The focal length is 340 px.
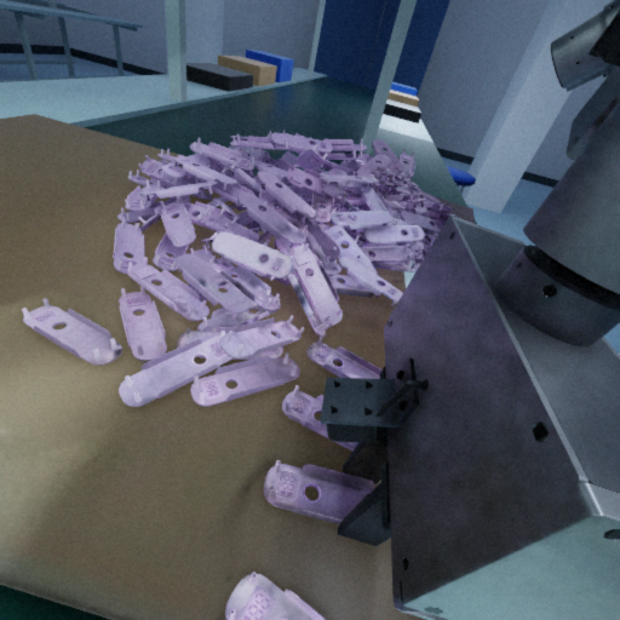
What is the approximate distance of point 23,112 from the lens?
73.2 centimetres

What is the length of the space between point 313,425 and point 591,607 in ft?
0.63

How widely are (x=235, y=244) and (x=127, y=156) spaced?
437 mm

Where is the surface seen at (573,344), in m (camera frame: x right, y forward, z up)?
(0.083, 0.106, -0.011)

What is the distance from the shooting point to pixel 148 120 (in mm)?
932

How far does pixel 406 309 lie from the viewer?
0.19m

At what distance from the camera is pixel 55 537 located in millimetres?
185

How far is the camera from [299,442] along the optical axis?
0.848 ft

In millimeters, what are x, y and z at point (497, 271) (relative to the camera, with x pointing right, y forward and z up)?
(75, 135, 15)

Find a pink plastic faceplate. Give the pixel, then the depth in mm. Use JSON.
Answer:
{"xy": [333, 504], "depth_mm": 223}

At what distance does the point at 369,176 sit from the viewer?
52.2cm

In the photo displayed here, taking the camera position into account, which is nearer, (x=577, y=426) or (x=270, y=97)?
(x=577, y=426)

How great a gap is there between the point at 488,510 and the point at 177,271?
1.246 feet

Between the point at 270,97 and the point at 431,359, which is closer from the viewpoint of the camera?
the point at 431,359

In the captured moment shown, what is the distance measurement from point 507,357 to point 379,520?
0.13 metres

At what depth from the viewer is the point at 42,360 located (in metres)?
0.27

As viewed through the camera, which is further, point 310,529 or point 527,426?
point 310,529

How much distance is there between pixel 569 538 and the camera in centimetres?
6.6
